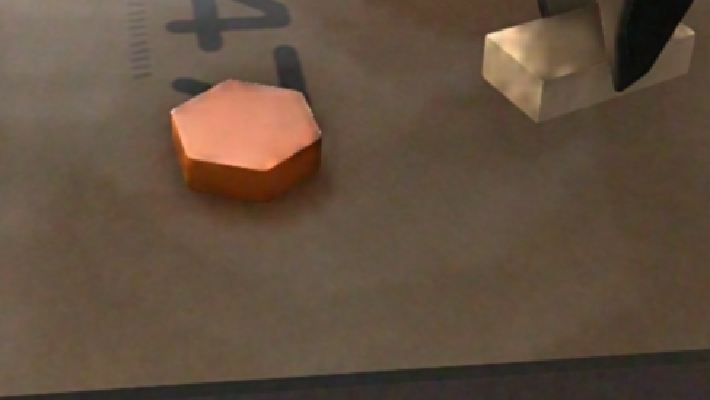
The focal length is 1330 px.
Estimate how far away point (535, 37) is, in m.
0.39
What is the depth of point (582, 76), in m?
0.38
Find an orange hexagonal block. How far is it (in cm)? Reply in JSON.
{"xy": [270, 127], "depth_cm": 46.1}
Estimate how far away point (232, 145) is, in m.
0.45
